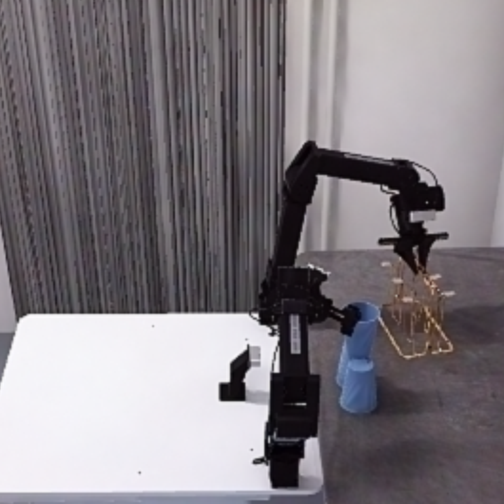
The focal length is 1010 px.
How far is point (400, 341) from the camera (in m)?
2.49
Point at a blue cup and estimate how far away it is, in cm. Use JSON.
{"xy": [352, 400], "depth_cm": 225.0}
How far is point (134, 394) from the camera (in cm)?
231.4
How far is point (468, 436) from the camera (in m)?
2.19
